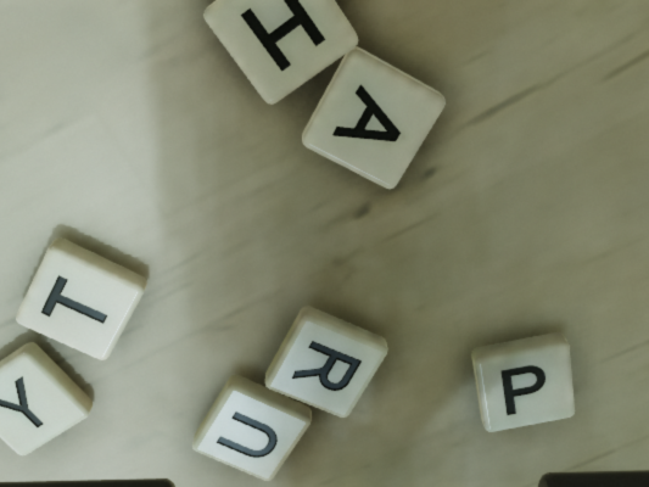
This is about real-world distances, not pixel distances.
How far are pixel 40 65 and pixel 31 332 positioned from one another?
0.176 ft

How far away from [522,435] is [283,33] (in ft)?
0.328

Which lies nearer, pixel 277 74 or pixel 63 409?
pixel 277 74

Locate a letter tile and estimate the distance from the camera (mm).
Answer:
[362,104], 129 mm

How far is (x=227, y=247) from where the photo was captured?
0.475ft

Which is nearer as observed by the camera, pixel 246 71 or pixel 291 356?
pixel 246 71

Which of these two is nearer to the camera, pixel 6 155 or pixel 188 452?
pixel 6 155

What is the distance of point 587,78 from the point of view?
5.27 inches

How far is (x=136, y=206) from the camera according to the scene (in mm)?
141

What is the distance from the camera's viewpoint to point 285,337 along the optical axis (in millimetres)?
152

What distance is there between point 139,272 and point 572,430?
98 millimetres

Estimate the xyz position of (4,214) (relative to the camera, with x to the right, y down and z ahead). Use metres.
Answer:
(-0.059, -0.005, 0.140)

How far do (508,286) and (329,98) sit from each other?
0.053m

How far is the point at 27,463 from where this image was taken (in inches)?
6.44

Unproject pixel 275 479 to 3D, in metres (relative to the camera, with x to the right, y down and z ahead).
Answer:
(-0.011, 0.052, 0.168)

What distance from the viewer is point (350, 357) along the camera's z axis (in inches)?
5.91

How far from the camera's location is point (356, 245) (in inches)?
5.72

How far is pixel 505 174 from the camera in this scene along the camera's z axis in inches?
5.53
